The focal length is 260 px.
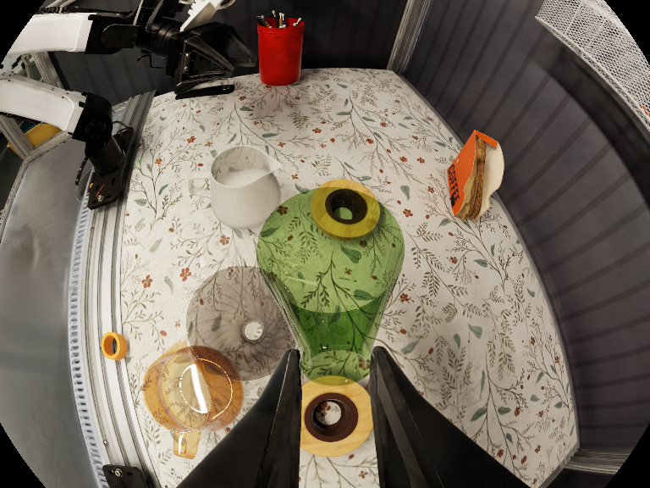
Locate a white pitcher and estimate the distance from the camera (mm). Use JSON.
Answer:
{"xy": [239, 179], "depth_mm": 383}

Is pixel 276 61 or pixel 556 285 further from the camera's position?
pixel 276 61

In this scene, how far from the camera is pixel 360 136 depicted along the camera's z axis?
474 mm

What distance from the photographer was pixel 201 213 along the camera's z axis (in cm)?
35.9

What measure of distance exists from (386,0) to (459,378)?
87.1cm

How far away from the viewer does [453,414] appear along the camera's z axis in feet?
0.88

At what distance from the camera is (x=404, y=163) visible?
45.5 cm

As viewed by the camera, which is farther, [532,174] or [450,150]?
[450,150]

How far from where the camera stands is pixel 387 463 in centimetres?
6.5

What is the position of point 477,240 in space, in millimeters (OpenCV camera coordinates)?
(271, -7, 398)

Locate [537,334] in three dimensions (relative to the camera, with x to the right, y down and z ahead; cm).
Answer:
(38.5, 16.3, 32.9)

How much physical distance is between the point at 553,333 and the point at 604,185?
289 millimetres

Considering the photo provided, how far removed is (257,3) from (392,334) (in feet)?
2.45

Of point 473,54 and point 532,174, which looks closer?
point 532,174

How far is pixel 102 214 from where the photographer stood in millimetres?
335

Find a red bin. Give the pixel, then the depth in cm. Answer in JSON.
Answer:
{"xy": [275, 58], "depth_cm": 46.2}

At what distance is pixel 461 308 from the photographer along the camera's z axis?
339 millimetres

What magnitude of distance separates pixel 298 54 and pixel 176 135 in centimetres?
32.8

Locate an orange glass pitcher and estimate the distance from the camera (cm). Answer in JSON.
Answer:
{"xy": [176, 383], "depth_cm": 24.7}

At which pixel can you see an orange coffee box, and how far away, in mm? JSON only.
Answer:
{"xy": [456, 174], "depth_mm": 417}

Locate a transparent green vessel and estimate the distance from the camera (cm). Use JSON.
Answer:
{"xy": [336, 279], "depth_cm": 10.6}

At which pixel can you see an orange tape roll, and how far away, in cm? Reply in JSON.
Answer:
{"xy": [105, 346], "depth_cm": 23.9}

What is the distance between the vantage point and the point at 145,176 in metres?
0.38
